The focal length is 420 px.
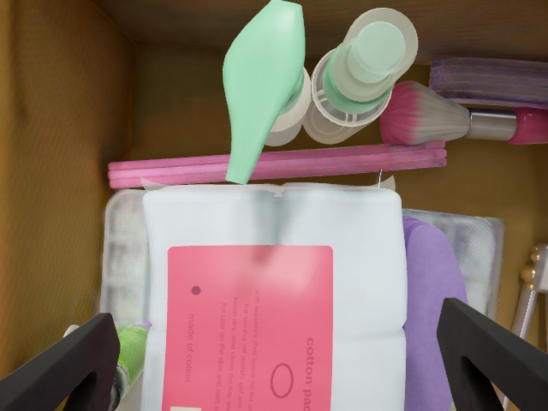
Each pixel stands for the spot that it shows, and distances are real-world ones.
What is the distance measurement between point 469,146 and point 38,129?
0.196 m

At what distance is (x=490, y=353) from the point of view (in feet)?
0.286

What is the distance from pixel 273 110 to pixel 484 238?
13.6 centimetres

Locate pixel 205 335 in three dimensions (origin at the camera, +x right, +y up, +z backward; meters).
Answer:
(-0.024, -0.047, -0.150)

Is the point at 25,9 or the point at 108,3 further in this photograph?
the point at 108,3

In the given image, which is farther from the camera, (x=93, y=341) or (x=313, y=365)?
(x=313, y=365)

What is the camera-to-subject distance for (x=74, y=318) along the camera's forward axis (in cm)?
17.6

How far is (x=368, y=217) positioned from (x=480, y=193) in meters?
0.102

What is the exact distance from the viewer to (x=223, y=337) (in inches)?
5.90

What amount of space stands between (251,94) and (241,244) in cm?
6.4

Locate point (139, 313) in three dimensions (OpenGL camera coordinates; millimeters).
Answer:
(-62, -50, -194)

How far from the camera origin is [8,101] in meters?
0.126

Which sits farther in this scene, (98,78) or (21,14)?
(98,78)

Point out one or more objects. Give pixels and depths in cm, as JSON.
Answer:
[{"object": "brush", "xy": [415, 114], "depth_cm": 18.7}, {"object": "pink strip", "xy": [271, 162], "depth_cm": 19.1}, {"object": "pump bottle", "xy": [267, 42], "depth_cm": 9.8}]

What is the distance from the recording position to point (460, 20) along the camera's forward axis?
153mm

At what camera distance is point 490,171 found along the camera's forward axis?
0.709ft

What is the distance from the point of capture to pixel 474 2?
13.8cm

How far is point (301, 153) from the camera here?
0.631 ft
